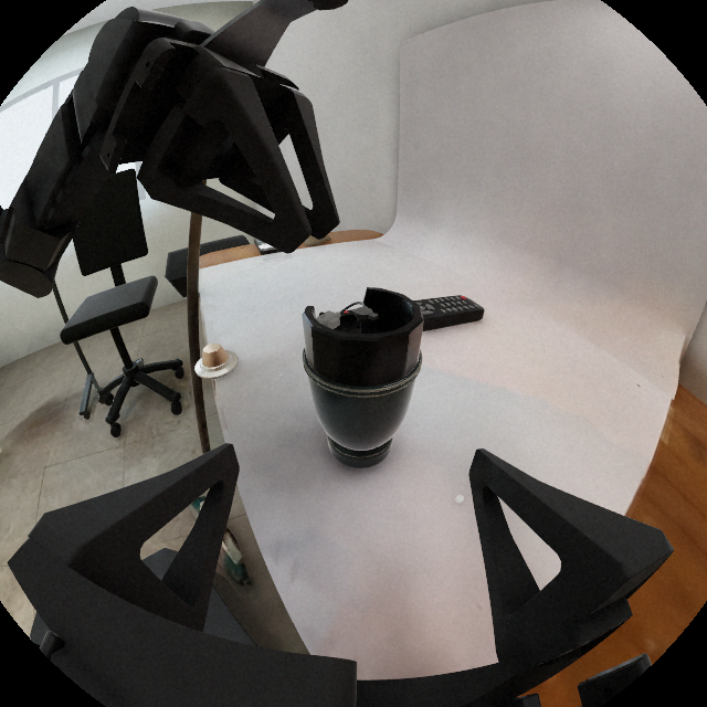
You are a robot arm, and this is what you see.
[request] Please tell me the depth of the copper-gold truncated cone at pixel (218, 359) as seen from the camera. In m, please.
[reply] It's about 0.257 m away.
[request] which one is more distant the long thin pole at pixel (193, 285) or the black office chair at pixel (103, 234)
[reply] The black office chair, I'd say.
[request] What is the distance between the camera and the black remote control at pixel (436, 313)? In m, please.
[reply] It's about 0.325 m away.
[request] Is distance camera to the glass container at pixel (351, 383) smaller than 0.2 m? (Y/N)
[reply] Y.
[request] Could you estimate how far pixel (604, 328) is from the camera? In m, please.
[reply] I'd say 0.318 m.
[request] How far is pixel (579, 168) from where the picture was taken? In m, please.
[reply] Pixel (579, 168) sits about 0.288 m away.
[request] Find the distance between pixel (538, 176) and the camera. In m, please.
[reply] Somewhere near 0.355 m.
